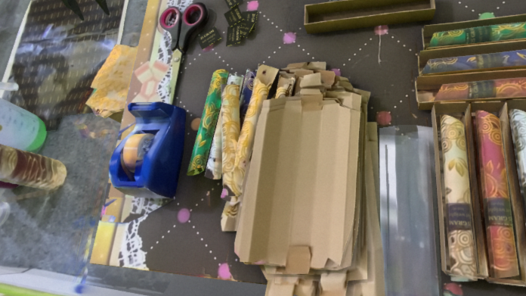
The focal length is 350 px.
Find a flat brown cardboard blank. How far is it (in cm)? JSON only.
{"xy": [322, 195], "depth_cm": 29.3}
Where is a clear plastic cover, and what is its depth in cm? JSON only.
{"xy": [413, 144], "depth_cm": 29.5}
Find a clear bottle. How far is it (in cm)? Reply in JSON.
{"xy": [36, 173], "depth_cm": 63.6}
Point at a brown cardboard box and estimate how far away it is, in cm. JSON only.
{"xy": [373, 10], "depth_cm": 35.8}
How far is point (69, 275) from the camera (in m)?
0.633
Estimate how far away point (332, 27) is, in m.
0.359
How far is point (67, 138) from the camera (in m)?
0.733
